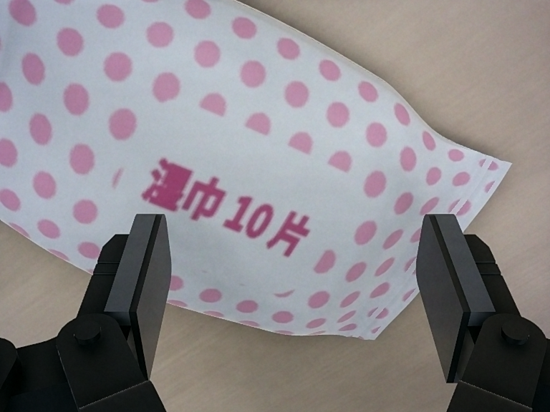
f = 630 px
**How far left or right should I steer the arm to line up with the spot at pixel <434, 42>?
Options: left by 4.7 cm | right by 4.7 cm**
right by 4.7 cm

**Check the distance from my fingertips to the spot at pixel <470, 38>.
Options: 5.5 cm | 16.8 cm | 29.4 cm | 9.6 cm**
9.6 cm

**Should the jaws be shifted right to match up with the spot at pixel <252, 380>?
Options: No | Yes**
No

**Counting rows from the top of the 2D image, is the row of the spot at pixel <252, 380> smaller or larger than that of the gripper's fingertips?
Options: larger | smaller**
larger

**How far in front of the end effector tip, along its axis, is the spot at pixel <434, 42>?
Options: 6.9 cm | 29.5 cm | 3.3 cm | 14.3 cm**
6.9 cm

